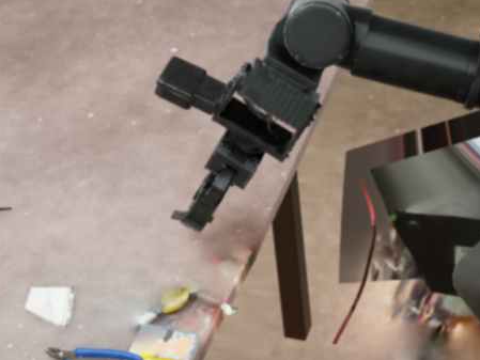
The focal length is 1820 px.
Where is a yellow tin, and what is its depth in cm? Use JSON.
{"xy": [179, 300], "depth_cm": 220.4}
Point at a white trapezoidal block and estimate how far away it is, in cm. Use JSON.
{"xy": [57, 304], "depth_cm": 221.9}
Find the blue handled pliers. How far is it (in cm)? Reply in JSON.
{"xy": [56, 354], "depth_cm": 215.9}
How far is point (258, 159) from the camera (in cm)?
212.7
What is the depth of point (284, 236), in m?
3.013
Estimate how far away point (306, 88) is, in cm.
208.8
